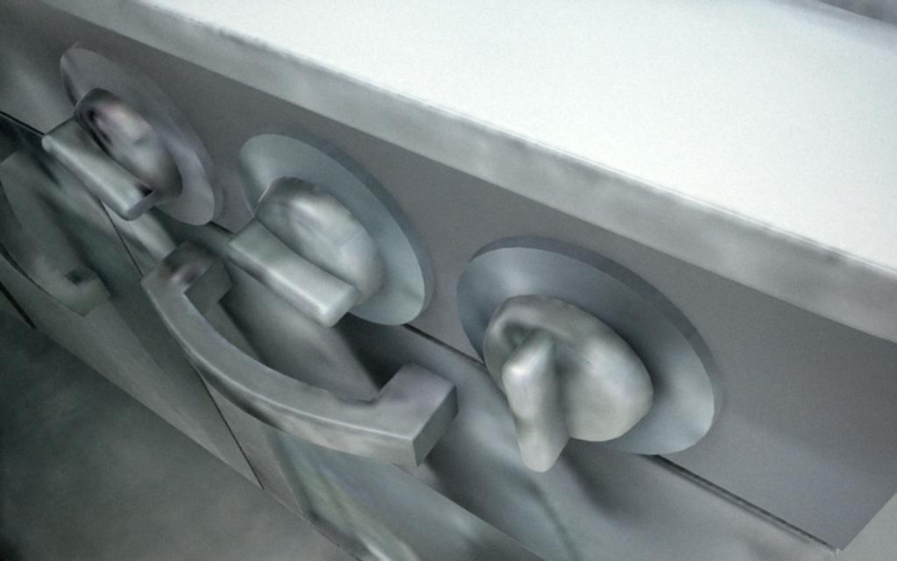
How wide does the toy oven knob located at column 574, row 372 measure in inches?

1.0 inches or so.

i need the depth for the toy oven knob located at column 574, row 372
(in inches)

5.5 inches or so.

